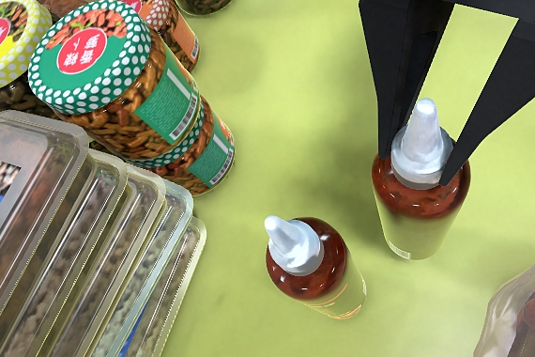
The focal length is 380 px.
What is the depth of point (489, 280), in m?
0.329
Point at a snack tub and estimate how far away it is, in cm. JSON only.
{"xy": [80, 340], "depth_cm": 28.1}
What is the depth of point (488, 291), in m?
0.325
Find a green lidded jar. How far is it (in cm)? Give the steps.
Position in the image: (156, 114)
Endpoints: (99, 142), (182, 64)
Size in pixels = sqrt((182 - 99)**2 + (142 - 64)**2) = 114 px
Actual size ~ 9.4 cm
Depth = focal length * actual size / size in pixels = 380 * 9.4 / 114 = 31.3 cm
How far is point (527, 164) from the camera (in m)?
0.359
